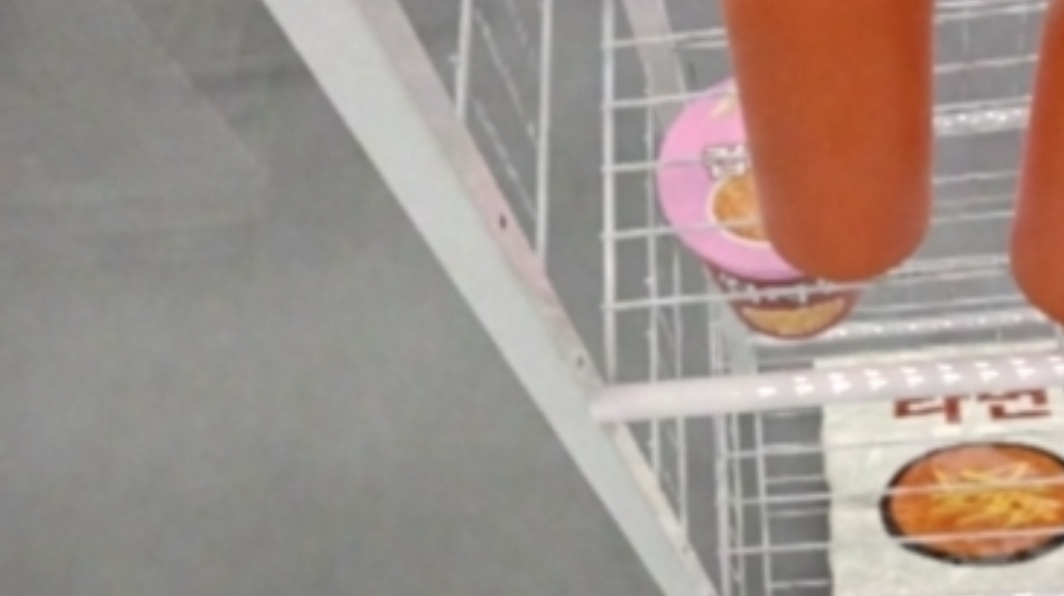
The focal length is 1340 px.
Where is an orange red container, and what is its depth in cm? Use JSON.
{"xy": [864, 24], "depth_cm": 28.0}
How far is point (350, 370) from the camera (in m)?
1.07
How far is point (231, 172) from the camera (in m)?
1.18
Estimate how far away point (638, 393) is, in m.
0.37
